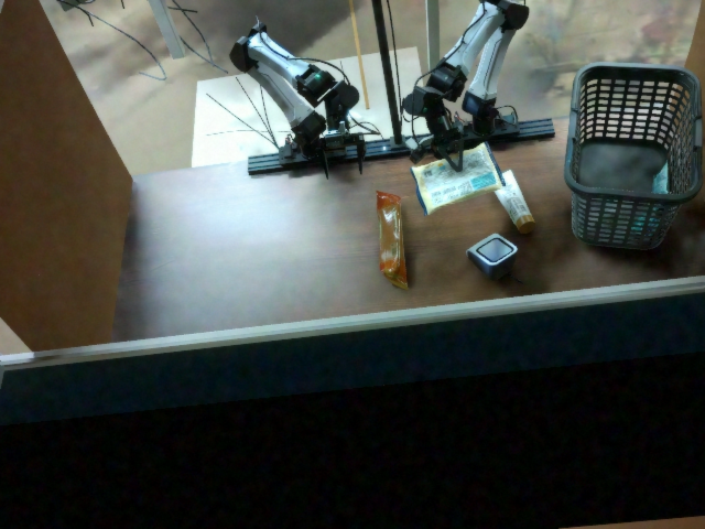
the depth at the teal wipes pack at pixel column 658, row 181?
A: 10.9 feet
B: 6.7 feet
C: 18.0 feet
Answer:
B
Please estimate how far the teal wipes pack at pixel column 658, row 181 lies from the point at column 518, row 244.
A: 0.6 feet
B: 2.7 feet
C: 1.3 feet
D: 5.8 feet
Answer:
C
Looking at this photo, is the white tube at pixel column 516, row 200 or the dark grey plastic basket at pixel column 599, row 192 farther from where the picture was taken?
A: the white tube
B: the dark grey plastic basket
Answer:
A
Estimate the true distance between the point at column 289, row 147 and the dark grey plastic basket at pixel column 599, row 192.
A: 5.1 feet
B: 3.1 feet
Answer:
B
